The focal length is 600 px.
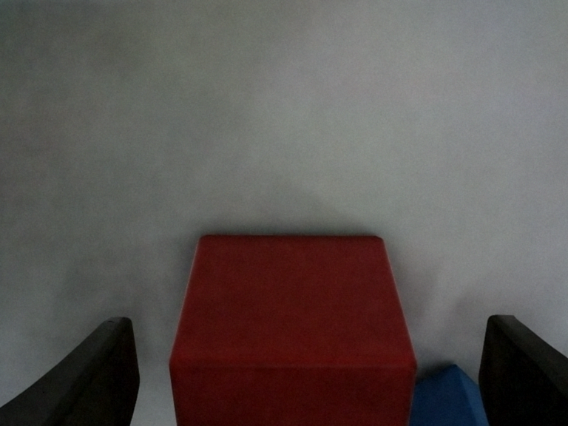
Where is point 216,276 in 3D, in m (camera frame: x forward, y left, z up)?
(0.141, 0.016, -0.015)

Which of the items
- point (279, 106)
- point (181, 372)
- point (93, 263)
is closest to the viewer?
point (181, 372)

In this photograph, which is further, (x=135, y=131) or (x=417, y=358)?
(x=417, y=358)

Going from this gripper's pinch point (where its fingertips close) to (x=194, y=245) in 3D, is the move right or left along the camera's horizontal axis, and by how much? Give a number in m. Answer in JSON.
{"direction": "left", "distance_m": 0.031}

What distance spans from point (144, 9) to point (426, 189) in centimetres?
8.0

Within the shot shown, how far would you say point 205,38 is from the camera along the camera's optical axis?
13.4 centimetres

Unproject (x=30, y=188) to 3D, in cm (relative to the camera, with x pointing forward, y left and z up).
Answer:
(15.3, 6.5, 0.6)

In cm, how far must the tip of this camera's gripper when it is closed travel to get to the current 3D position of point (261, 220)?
3.7

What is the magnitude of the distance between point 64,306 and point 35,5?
8.4 cm

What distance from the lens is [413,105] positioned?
0.14 meters

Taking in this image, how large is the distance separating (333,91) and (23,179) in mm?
81

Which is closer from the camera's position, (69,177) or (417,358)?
(69,177)

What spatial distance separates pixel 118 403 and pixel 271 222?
2.28 inches

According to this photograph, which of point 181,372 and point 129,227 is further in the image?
point 129,227

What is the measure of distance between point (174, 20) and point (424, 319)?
4.23 inches

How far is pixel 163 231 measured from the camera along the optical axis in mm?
159

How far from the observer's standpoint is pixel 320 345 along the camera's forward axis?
12.0cm

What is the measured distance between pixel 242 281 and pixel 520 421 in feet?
0.22

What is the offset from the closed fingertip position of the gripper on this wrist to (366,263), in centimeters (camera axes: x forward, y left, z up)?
(-0.4, -1.4, 2.3)

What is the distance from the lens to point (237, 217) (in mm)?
157

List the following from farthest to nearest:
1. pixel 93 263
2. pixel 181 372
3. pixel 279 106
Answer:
pixel 93 263 → pixel 279 106 → pixel 181 372

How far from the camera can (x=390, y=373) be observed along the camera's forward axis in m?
0.12

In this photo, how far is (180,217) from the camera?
15.7 cm

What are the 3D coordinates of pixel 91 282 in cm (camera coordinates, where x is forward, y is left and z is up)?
(16.8, 5.4, -1.9)

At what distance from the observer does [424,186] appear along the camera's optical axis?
0.15m

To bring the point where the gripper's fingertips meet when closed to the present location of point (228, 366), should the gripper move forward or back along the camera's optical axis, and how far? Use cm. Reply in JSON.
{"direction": "back", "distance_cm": 3.4}

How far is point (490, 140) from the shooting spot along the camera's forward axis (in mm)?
146
